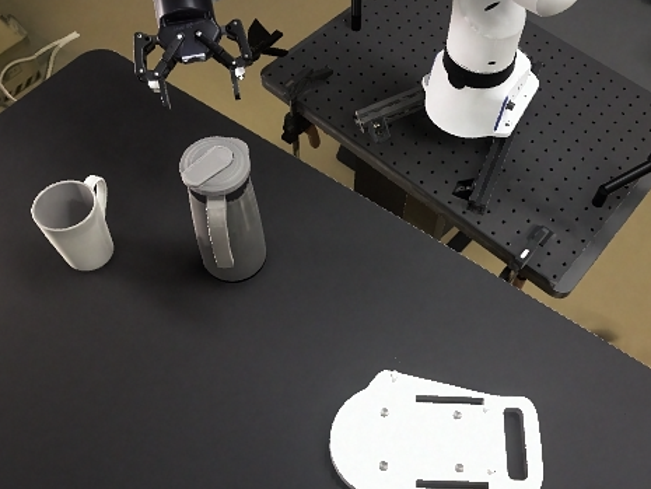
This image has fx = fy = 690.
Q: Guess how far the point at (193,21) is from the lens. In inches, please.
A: 36.7 inches
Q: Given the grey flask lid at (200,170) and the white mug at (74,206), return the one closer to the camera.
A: the grey flask lid
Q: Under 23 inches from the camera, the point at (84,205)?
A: no
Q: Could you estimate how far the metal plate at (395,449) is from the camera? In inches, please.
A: 36.1 inches
